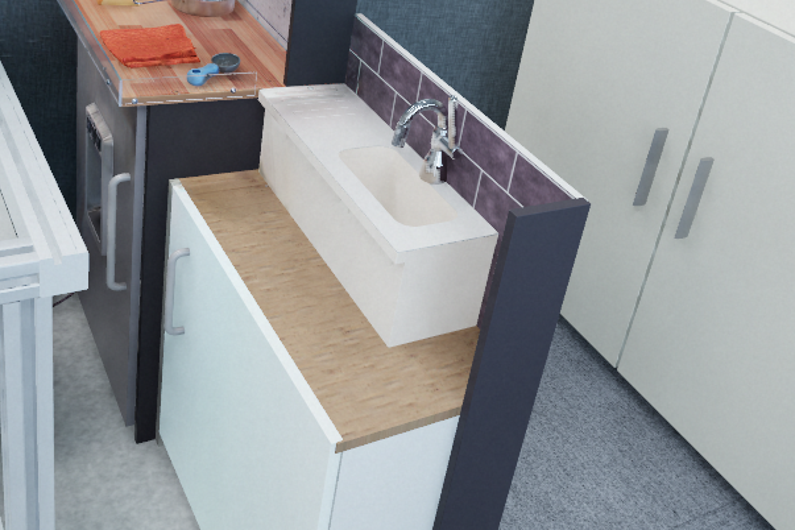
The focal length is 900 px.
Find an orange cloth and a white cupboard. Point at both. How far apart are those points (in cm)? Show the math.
Orange cloth: pixel (178, 49), depth ≈ 118.6 cm
White cupboard: pixel (284, 468), depth ≈ 90.0 cm
Difference in the image plane ≈ 48.5 cm
Depth difference = 118.6 - 90.0 = 28.6 cm
Straight-line distance = sqrt(difference in the image plane^2 + depth difference^2) = sqrt(48.5^2 + 28.6^2) = 56.3 cm
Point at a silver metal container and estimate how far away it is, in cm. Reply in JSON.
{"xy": [191, 3], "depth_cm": 131.3}
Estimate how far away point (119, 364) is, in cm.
130.0
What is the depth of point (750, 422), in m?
1.355
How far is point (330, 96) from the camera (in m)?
1.163
